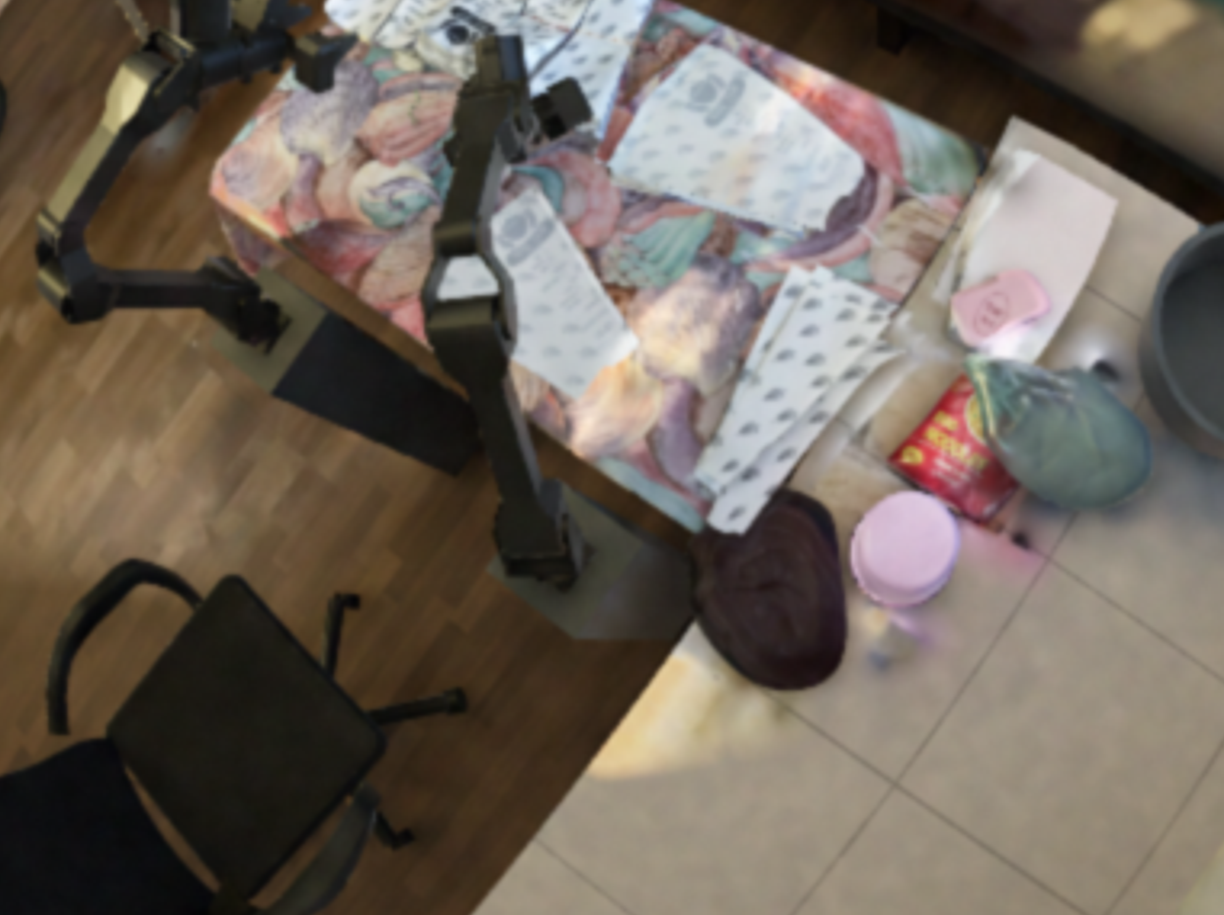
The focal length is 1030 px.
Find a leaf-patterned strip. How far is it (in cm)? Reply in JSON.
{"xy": [743, 502], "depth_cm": 113.2}
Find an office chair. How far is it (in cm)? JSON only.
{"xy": [97, 890], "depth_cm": 136.6}
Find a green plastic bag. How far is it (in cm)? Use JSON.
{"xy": [1084, 422], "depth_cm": 99.0}
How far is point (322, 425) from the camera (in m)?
2.168
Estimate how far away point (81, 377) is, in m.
2.406
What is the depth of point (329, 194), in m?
1.435
